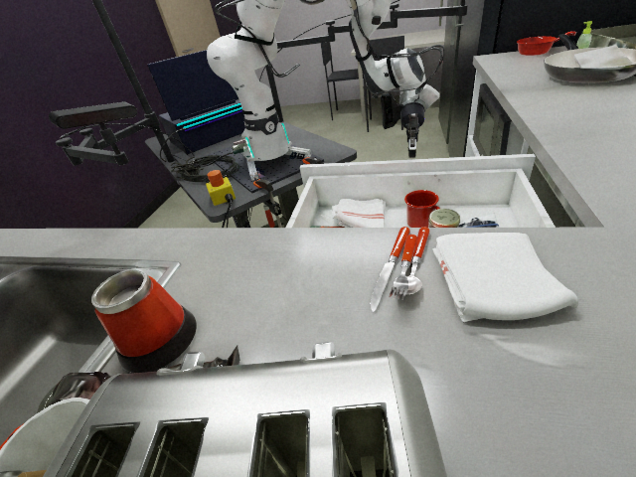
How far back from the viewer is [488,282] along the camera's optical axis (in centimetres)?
46.9

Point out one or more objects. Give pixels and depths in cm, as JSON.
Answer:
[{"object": "tall dark grey panel", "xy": [471, 40], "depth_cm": 184.0}, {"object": "metal rimmed container", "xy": [137, 282], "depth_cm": 48.8}, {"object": "frying pan", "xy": [564, 65], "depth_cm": 127.2}, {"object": "white folded towel", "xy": [516, 269], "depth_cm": 47.9}]

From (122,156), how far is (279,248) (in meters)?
0.501

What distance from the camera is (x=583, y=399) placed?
0.354 meters

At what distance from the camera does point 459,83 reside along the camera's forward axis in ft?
7.244

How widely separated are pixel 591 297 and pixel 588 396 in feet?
0.522

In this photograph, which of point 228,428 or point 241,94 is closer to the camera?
point 228,428

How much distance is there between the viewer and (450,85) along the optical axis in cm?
256.4

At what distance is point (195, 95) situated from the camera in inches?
56.15

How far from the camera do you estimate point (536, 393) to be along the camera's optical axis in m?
0.368

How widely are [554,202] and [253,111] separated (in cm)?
95.1

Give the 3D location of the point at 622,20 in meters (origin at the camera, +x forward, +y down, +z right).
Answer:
(1.487, -1.026, 1.433)

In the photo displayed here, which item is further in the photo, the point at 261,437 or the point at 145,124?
the point at 145,124

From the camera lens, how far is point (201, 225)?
100.80 inches

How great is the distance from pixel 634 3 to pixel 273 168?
1819 millimetres

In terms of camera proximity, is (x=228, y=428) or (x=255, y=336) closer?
(x=228, y=428)

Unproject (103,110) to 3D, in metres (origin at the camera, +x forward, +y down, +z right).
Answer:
(0.771, -0.295, -0.493)

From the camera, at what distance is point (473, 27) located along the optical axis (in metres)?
1.792
